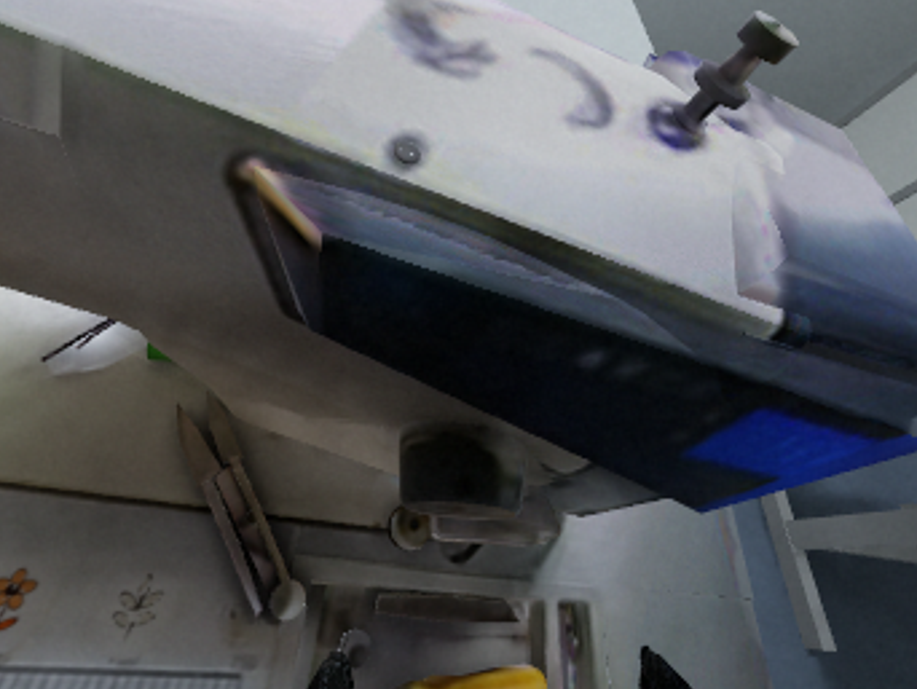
1. If the hand keeps moving straight where it points, how far until the fingertips are level with the spot at pixel (x=403, y=124), in millimeters?
About 33 millimetres.
2. Tell me whether the metal thread snips at (x=245, y=516) sits left of the fingers. (yes/no)
yes
3. Please say if the white sewing machine at (x=14, y=124) is on the left or right of the tool.
It's left for the white sewing machine at (x=14, y=124).
4. Determine the vertical component, in the gripper camera image, of the spot at pixel (x=403, y=124)'s offset from the gripper's pointing line. Give it in millimeters.
115 millimetres up.
5. How far apart are the fingertips and the dark cylindrical knob at (x=481, y=478), in millimeters?
It measures 63 millimetres.
6. From the fingertips, how far forward (along the gripper axis) is the metal thread snips at (x=245, y=516), in millimeters?
The metal thread snips at (x=245, y=516) is 114 millimetres ahead.
